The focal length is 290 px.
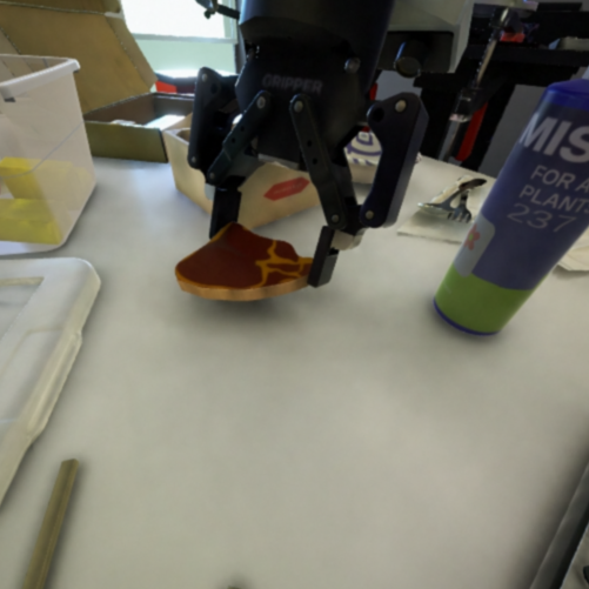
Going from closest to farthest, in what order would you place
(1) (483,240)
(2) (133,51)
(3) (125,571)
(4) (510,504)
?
(3) (125,571) < (4) (510,504) < (1) (483,240) < (2) (133,51)

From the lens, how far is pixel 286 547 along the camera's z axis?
0.367 ft

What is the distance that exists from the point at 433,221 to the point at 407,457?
0.27m

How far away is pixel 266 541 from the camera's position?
0.11 metres

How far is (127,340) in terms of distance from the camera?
180 mm

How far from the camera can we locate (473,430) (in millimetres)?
151

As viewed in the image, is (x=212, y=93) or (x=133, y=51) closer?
(x=212, y=93)

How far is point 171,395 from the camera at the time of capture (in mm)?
155

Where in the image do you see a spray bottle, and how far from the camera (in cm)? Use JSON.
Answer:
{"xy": [521, 198], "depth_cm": 14.4}

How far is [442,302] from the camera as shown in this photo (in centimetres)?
20.5

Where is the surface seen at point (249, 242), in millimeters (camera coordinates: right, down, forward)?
(-31, -36, 200)

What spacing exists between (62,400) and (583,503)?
0.787ft

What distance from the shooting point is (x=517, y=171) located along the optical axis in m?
0.14

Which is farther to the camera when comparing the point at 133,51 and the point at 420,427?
the point at 133,51

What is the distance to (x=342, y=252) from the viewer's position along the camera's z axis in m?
0.27

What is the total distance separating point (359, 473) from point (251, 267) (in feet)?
0.42

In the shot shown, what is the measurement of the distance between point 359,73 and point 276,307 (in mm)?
143

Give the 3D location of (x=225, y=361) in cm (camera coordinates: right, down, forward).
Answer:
(-4.2, 4.1, 17.3)

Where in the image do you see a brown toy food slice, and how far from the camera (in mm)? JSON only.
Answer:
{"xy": [227, 268], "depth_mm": 184}
